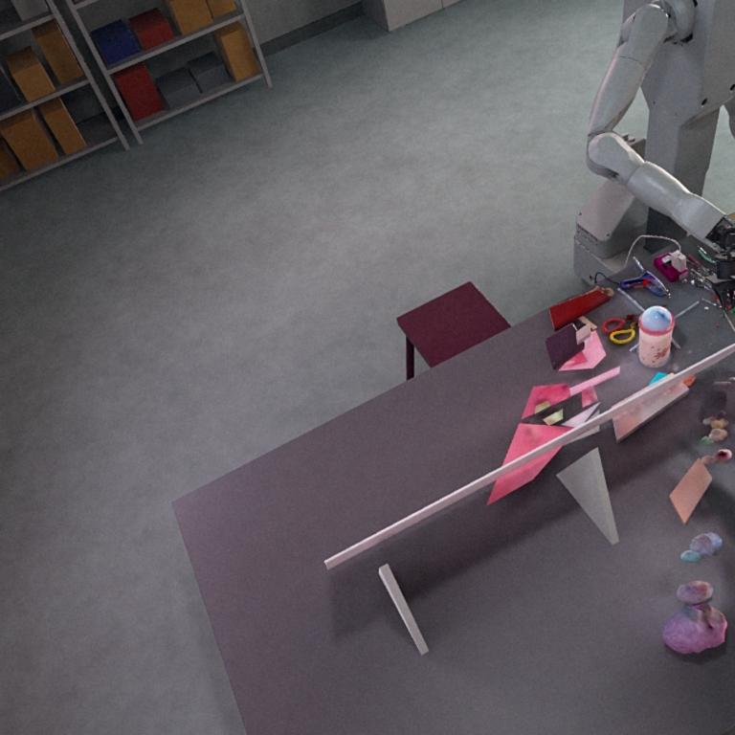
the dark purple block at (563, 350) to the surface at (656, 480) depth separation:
0.9 feet.
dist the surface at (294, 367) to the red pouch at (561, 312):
4.8 feet.
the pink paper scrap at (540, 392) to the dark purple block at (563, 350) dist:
0.5 feet.
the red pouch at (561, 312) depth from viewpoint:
7.5 feet.
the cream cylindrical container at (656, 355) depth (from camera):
6.8 feet.
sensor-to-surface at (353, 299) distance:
11.8 feet.
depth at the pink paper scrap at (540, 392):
7.0 feet.
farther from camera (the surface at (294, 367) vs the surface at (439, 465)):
The surface at (294, 367).
